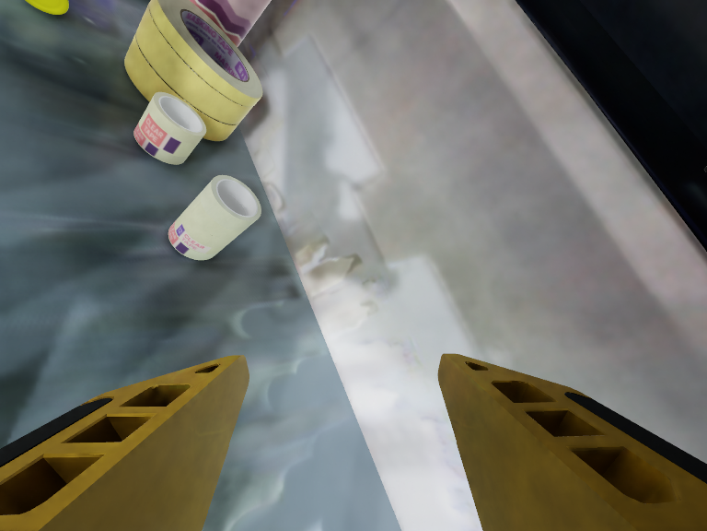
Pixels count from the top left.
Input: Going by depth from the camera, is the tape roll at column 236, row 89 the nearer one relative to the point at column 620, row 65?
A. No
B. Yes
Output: A
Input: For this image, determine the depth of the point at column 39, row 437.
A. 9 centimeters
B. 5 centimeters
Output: B
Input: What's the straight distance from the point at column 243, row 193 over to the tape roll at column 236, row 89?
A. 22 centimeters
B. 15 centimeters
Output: B
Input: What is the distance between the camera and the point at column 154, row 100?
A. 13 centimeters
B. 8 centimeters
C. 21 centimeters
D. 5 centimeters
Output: C
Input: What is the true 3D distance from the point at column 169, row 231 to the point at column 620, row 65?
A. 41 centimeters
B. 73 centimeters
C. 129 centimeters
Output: A
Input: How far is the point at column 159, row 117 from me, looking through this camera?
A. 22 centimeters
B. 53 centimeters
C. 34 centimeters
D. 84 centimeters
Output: A
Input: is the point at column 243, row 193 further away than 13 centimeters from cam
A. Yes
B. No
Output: A
